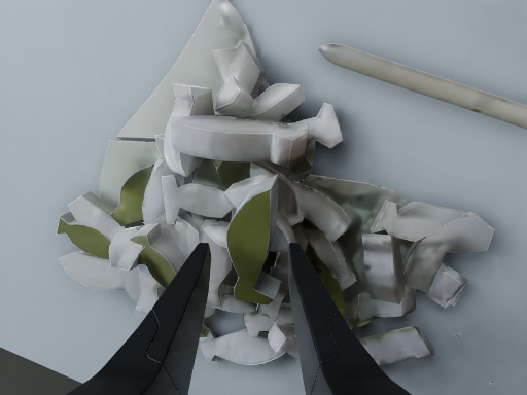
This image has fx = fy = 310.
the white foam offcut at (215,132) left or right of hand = left
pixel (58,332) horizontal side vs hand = left
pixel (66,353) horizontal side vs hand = left
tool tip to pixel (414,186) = 4 in
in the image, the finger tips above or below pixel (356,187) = below
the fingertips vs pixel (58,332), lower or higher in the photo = higher
